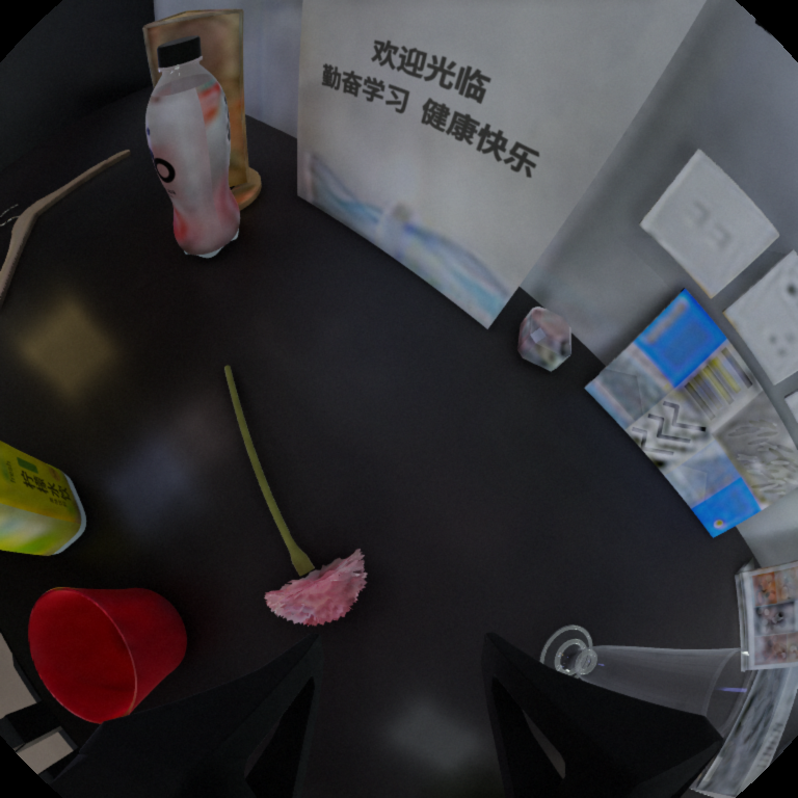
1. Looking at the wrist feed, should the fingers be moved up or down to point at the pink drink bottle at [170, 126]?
up
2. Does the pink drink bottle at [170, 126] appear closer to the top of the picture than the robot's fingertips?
yes
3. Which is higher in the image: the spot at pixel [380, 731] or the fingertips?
the fingertips
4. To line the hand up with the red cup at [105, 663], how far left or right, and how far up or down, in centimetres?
left: 18.4 centimetres, then down: 8.8 centimetres
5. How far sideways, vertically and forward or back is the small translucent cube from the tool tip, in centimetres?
right: 12.0 centimetres, then up: 11.9 centimetres, then forward: 19.3 centimetres
